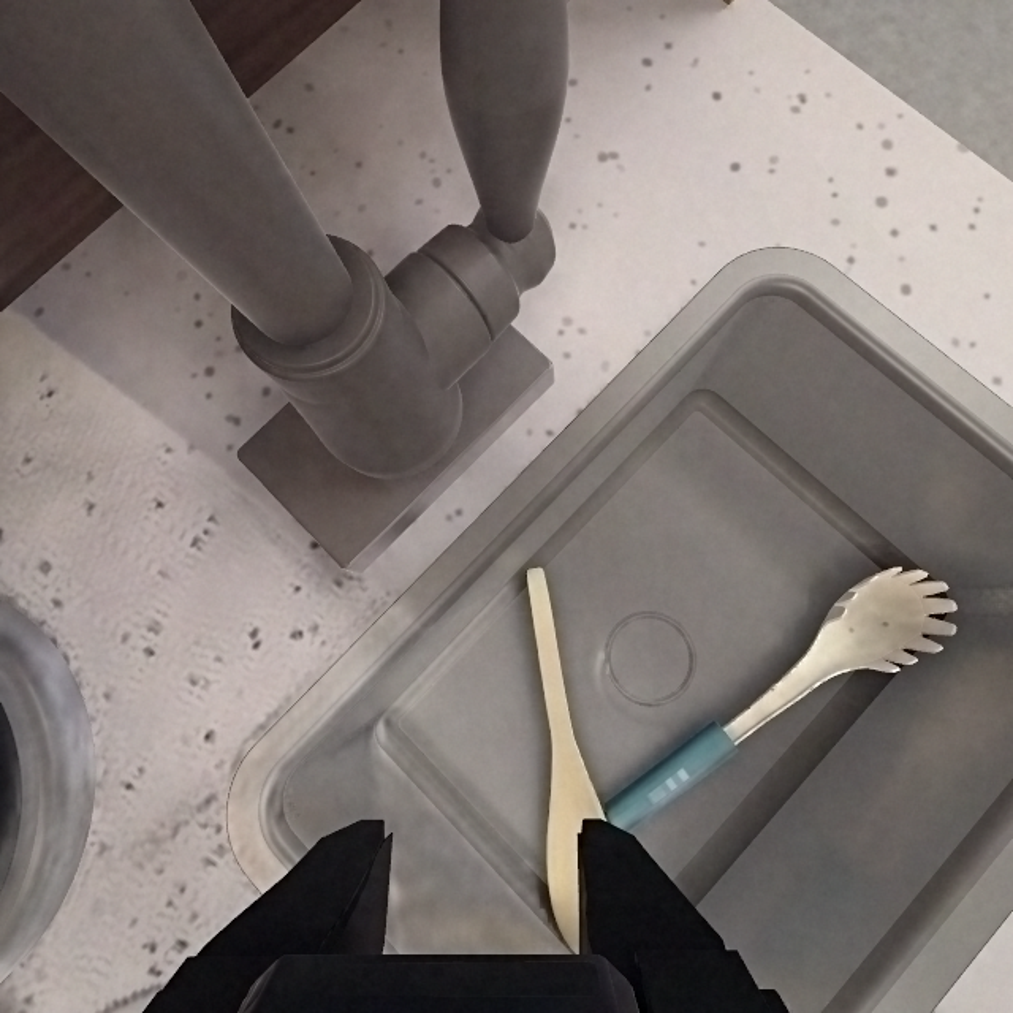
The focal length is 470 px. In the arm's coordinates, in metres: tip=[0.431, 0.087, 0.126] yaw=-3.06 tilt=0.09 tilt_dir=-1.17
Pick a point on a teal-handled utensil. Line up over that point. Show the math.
Teal-handled utensil: pixel (846, 633)
Going straight down, the gripper lands at: (502, 702)
Offset right in the image ≈ 0.150 m
Offset up in the image ≈ 0.031 m
Image right, in the arm's axes = (cos(yaw), sin(yaw)) = (cos(-3.06), sin(-3.06)) = (-0.997, -0.082)
Image up, in the arm's axes = (-sin(yaw), cos(yaw)) = (0.082, -0.997)
Move = offset right · image right + offset up · image up = 0.150 · (-0.997, -0.082) + 0.031 · (0.082, -0.997) = (-0.147, -0.043) m
New position = tip + move = (0.431, 0.087) + (-0.147, -0.043) = (0.284, 0.044) m
Length of the move = √((-0.147)² + (-0.043)²) = 0.153 m
Already lined up (within 0.02 m)? 0.153 ≥ 0.02, so no
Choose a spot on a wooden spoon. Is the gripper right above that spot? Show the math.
Wooden spoon: pixel (564, 822)
Going straight down, the gripper lands at: (502, 702)
Offset right in the image ≈ 0.025 m
Offset up in the image ≈ -0.045 m
Image right, in the arm's axes = (cos(yaw), sin(yaw)) = (cos(-3.06), sin(-3.06)) = (-0.997, -0.082)
Image up, in the arm's axes = (-sin(yaw), cos(yaw)) = (0.082, -0.997)
Move = offset right · image right + offset up · image up = 0.025 · (-0.997, -0.082) + (-0.045) · (0.082, -0.997) = (-0.029, 0.043) m
New position = tip + move = (0.431, 0.087) + (-0.029, 0.043) = (0.402, 0.130) m
Length of the move = √((-0.029)² + 0.043²) = 0.052 m
Lined up (within 0.02 m)? 0.052 ≥ 0.02, so no
